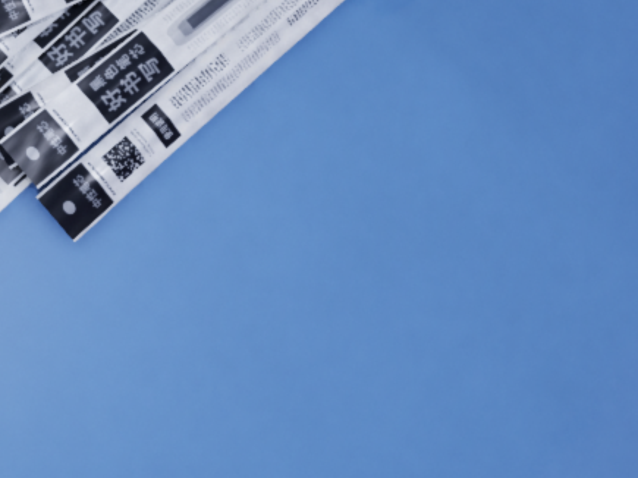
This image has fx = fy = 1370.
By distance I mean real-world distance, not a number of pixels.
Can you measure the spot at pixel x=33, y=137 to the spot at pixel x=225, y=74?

8.9 cm

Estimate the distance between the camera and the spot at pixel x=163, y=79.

57.7 cm

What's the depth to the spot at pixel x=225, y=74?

59.1 cm

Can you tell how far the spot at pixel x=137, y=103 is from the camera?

57.3 cm

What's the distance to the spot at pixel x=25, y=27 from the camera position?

56.3 cm

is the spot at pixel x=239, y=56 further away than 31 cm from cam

yes

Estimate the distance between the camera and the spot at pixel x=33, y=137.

55.8 cm

